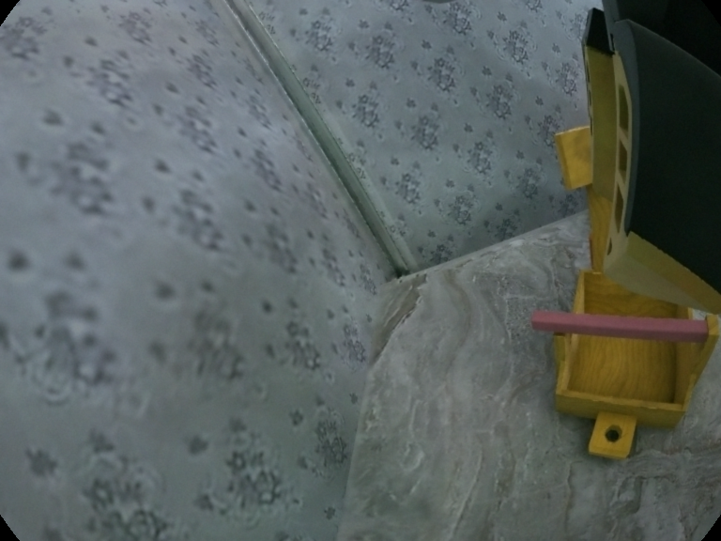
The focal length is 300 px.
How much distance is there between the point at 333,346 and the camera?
0.919ft

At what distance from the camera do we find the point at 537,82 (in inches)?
11.98

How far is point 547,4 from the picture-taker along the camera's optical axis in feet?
0.762

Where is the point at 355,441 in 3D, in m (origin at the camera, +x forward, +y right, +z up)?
(0.248, -0.005, -0.160)

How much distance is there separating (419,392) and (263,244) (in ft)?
0.632

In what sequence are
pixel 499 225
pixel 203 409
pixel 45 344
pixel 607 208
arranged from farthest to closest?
pixel 499 225 > pixel 607 208 > pixel 203 409 > pixel 45 344

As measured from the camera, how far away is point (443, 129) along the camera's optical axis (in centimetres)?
37.1

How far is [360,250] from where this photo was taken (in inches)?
16.59

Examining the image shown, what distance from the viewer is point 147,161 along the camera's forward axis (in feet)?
0.504

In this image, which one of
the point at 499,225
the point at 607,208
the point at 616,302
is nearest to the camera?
the point at 607,208

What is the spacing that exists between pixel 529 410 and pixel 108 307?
28.0 cm

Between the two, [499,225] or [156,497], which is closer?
[156,497]

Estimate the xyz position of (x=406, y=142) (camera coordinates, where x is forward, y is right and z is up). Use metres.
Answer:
(0.390, 0.065, 0.179)

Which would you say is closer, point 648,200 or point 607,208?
point 648,200

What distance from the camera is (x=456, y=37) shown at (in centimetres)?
29.4

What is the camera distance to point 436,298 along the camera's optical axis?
357 millimetres

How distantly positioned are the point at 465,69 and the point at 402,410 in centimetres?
41.2

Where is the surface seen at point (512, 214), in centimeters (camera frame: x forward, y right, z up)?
(42.2, 23.6, 8.7)

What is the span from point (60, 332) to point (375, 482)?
24.0cm

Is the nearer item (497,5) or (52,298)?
(52,298)

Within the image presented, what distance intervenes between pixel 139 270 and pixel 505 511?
269 mm

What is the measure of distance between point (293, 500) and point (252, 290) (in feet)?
0.511

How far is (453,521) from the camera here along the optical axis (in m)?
0.148
